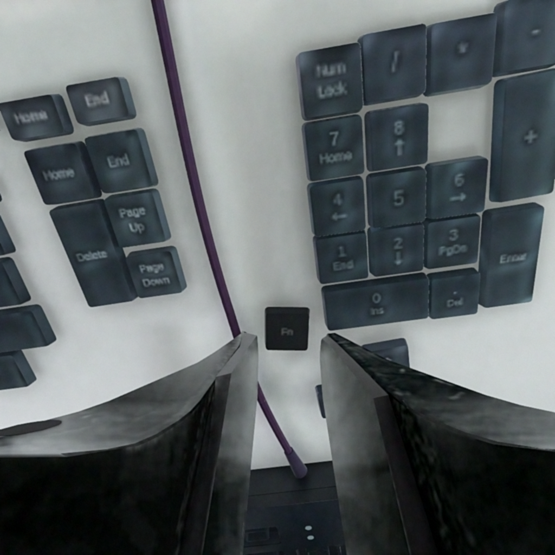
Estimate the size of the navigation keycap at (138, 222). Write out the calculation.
True span: about 1.6 cm
Edges: (130, 191), (144, 244)
Apparent span = sqrt((144 - 130)^2 + (244 - 191)^2) = 55 px
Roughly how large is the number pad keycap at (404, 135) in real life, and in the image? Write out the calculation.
True span: about 1.7 cm
Edges: (365, 141), (428, 132)
Apparent span = sqrt((428 - 365)^2 + (141 - 132)^2) = 64 px
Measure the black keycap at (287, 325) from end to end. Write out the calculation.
True span: about 1.6 cm
Edges: (287, 306), (287, 350)
Apparent span = 350 - 306 = 44 px
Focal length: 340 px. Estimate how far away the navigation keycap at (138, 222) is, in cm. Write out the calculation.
Distance = focal length * true span / apparent span = 340 * 1.6 / 55 = 9.9 cm
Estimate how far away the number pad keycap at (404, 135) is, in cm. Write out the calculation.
Distance = focal length * true span / apparent span = 340 * 1.7 / 64 = 9.0 cm
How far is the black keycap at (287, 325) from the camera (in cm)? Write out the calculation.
Distance = focal length * true span / apparent span = 340 * 1.6 / 44 = 12.4 cm
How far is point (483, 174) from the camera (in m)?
0.10
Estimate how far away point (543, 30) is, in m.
0.08
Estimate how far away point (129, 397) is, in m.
0.05
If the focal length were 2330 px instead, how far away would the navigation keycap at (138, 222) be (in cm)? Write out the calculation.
Distance = focal length * true span / apparent span = 2330 * 1.6 / 55 = 67.8 cm
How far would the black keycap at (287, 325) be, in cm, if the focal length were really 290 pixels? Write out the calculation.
Distance = focal length * true span / apparent span = 290 * 1.6 / 44 = 10.5 cm
